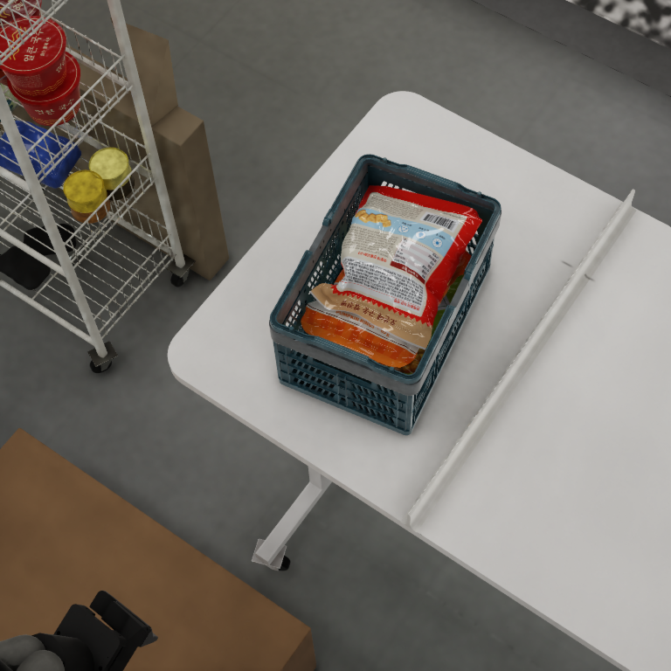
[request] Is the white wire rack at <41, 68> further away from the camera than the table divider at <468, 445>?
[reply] yep
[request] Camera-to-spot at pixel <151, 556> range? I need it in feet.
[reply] 6.9 feet
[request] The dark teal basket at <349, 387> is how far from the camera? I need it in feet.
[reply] 5.3 feet
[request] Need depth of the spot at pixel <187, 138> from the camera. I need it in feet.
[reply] 7.3 feet
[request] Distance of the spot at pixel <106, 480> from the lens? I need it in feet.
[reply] 8.0 feet
